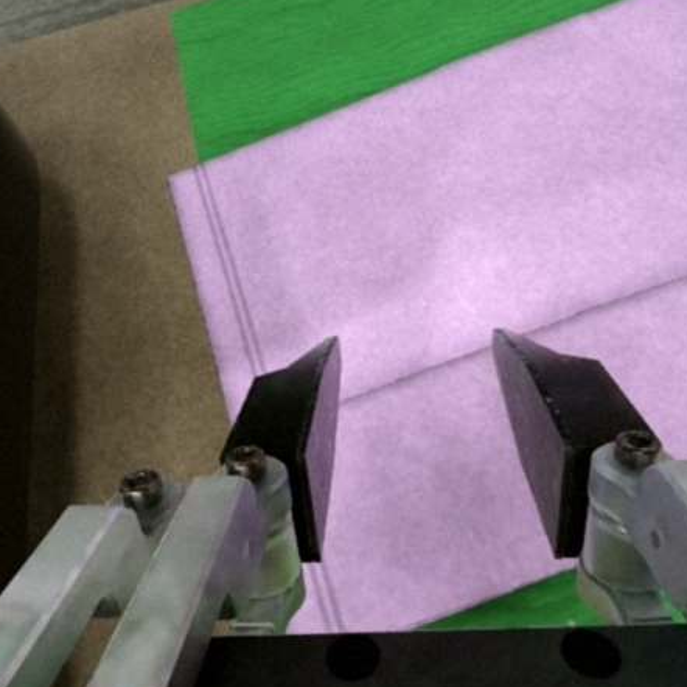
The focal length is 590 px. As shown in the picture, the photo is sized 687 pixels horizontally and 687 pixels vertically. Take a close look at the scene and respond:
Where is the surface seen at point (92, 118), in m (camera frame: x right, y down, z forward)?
(-0.194, -0.172, 0.469)

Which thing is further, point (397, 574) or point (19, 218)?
point (19, 218)

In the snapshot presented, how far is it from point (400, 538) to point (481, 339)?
3.16 inches

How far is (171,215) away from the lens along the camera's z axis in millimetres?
408

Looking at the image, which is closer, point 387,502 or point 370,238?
point 387,502

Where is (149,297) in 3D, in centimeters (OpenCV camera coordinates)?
(-12.4, -2.8, 37.9)

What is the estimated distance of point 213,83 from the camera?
32.1 centimetres

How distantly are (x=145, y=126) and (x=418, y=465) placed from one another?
370 mm

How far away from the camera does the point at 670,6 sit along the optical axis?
27.9 centimetres

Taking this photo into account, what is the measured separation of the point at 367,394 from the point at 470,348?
4.2 centimetres

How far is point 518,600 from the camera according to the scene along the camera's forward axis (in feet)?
0.596

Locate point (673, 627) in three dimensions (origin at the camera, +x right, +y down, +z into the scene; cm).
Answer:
(2.8, 2.4, 4.8)

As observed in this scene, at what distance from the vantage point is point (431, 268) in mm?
239

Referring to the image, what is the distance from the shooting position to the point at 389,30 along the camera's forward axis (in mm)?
315

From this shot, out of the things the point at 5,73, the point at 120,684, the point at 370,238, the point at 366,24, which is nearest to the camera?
the point at 120,684

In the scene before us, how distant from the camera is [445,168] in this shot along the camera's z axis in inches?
10.29

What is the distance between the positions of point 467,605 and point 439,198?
0.532 ft

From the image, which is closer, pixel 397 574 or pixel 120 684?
pixel 120 684

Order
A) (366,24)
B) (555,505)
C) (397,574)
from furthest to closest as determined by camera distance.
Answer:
(366,24), (397,574), (555,505)

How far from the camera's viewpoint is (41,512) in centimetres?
32.4

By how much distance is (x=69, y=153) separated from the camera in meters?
0.456

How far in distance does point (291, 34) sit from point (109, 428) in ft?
0.789

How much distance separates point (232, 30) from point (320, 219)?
0.151m
